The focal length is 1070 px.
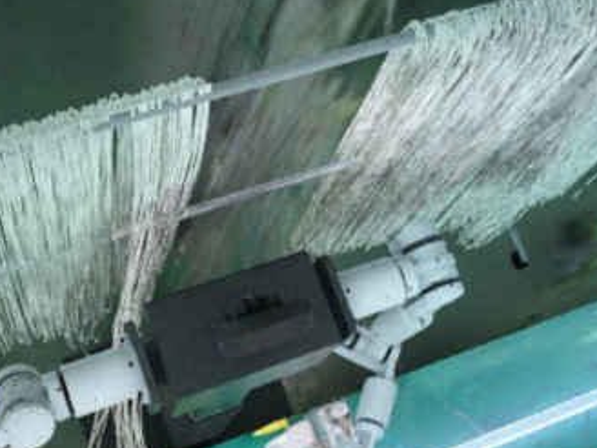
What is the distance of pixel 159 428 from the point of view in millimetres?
3020

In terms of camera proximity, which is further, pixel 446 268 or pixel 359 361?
pixel 359 361

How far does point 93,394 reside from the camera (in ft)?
5.994

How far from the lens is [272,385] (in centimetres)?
311.2

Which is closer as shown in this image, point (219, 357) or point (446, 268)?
point (219, 357)

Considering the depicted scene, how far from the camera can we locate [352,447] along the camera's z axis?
215.0 cm

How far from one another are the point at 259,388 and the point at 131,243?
3.395 ft

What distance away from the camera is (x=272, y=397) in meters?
3.100

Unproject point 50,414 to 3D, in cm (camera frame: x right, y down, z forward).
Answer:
(-41.2, 31.6, 178.6)

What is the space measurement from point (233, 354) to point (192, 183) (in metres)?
0.446

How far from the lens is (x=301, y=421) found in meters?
2.551

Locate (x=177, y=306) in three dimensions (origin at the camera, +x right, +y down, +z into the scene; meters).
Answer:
(-0.208, 0.142, 1.841)

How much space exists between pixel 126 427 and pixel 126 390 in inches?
28.96

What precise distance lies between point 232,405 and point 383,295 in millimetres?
653

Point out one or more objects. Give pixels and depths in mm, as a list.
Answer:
- white glove [301,445]: 2544 mm

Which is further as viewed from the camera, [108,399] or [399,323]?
[399,323]

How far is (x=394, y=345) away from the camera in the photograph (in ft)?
7.539

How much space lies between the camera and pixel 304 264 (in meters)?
1.902
